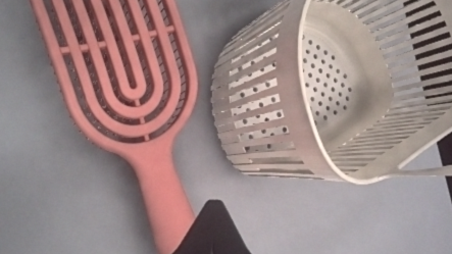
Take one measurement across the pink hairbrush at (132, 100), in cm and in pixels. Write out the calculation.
Real span ≈ 7.0 cm
Endpoints: (73, 120), (197, 79)
Span in pixels = √((197 - 73)² + (120 - 79)²) = 131 px
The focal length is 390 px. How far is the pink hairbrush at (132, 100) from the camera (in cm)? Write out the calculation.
Distance = focal length · real span / span in pixels = 390 · 7.0 / 131 = 20.8 cm
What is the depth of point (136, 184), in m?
0.239
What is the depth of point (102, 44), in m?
0.200
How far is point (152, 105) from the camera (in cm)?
21.3
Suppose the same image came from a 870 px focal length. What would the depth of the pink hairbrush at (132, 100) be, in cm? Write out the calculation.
Distance = focal length · real span / span in pixels = 870 · 7.0 / 131 = 46.5 cm
